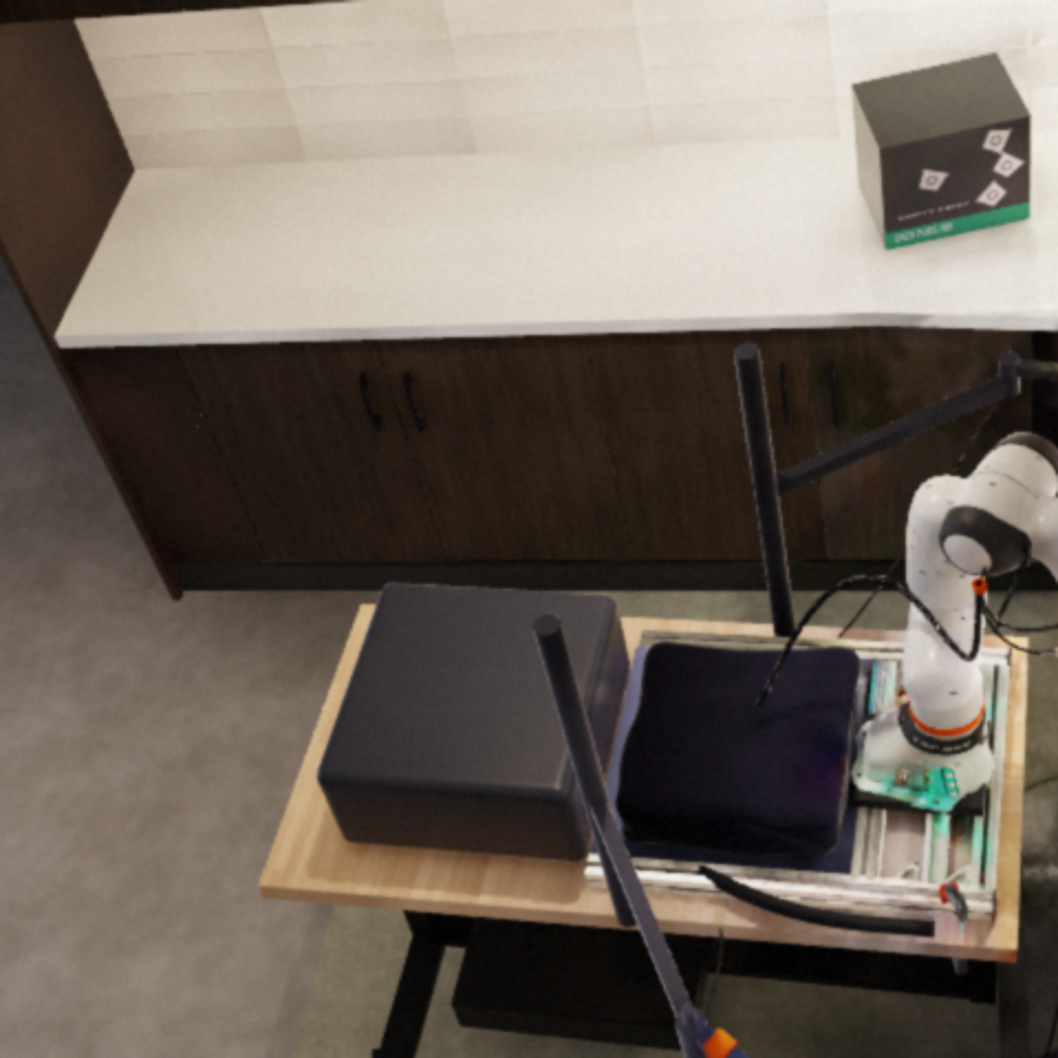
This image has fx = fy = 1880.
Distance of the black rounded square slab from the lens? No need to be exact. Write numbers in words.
two hundred ninety-four centimetres
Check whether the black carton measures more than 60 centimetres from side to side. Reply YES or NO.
NO
